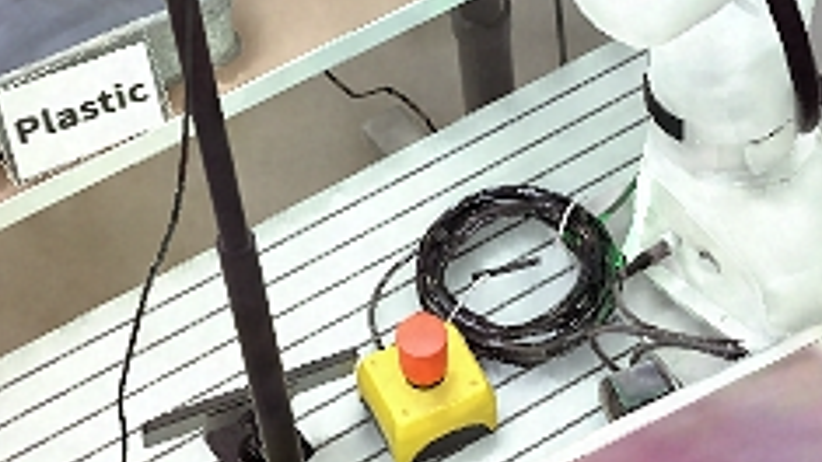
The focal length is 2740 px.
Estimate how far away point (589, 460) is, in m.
1.90
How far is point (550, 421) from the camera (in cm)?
199.4
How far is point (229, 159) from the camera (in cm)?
155.7
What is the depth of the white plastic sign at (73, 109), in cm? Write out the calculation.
True size ≈ 12.1 cm
Opposite edges: (0, 141), (159, 73)
Size in pixels = √((159 - 0)² + (141 - 73)²) = 173 px
Distance = focal length × true size / size in pixels = 2740 × 12.1 / 173 = 191.6 cm
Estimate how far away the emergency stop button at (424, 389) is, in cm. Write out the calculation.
True size ≈ 8.8 cm
Opposite edges: (371, 420), (475, 360)
Size in pixels = √((475 - 371)² + (420 - 360)²) = 120 px
Distance = focal length × true size / size in pixels = 2740 × 8.8 / 120 = 200.9 cm
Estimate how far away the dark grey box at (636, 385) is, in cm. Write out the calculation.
True size ≈ 5.3 cm
Opposite edges: (602, 403), (667, 370)
Size in pixels = √((667 - 602)² + (403 - 370)²) = 73 px
Distance = focal length × true size / size in pixels = 2740 × 5.3 / 73 = 198.9 cm
